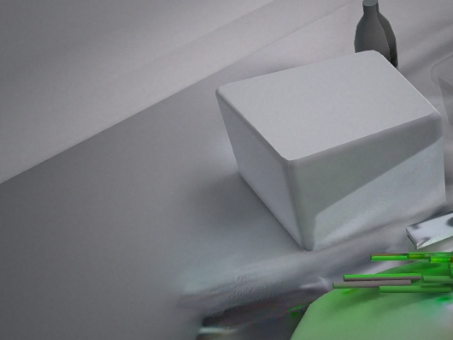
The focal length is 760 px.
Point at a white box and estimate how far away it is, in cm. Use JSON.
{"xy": [327, 140], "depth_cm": 113.9}
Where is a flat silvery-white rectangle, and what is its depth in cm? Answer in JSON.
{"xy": [441, 233], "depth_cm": 116.1}
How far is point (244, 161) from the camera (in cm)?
133.5
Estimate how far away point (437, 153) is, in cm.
118.7
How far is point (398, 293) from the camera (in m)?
1.122
